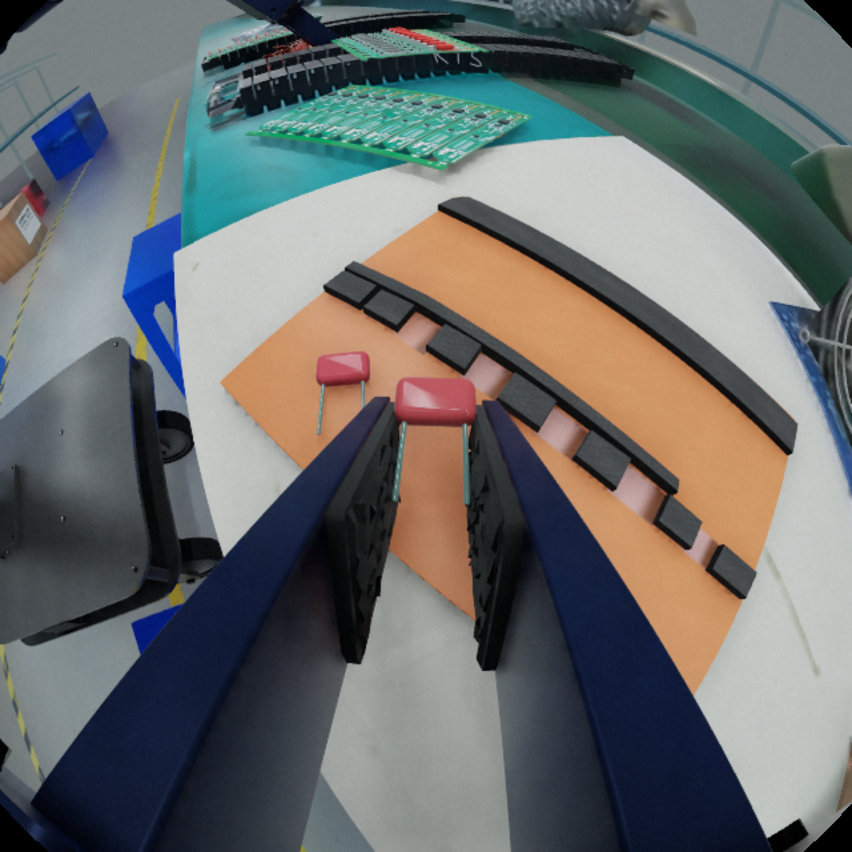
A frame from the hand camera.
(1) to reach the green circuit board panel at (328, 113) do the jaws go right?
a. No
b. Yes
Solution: a
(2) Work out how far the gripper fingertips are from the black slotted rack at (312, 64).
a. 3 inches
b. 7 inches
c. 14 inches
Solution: c
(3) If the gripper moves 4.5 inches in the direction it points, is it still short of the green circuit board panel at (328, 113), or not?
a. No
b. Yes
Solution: b
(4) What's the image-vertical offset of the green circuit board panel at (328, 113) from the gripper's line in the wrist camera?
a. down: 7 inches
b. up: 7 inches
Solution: b
